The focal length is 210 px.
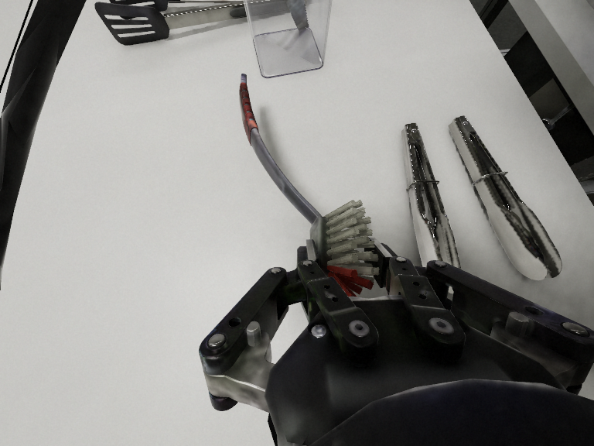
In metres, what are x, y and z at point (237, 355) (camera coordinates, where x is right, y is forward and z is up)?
(-0.021, 0.073, -0.046)

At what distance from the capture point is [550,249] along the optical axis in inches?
7.98

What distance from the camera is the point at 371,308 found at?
0.086 metres

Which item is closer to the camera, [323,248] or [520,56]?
[323,248]

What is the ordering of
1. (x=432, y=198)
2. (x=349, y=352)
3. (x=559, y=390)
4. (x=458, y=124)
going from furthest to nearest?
(x=458, y=124)
(x=432, y=198)
(x=349, y=352)
(x=559, y=390)

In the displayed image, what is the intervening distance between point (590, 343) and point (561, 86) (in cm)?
103.9

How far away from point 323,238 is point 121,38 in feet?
1.469

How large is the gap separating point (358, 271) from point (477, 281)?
0.055m

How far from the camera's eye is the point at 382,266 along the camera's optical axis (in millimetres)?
129

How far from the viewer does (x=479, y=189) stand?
0.239 m

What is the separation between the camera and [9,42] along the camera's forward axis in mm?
337

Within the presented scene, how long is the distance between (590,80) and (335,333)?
0.491 metres

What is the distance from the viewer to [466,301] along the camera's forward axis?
0.314 feet

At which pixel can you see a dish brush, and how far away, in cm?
(346, 259), 11.8 cm

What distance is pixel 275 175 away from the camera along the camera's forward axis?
0.579 ft

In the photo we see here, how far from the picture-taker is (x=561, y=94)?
0.644 m

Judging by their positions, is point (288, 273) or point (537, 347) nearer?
point (537, 347)

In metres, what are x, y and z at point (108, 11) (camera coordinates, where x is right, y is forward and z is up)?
(-0.262, 0.289, 0.295)
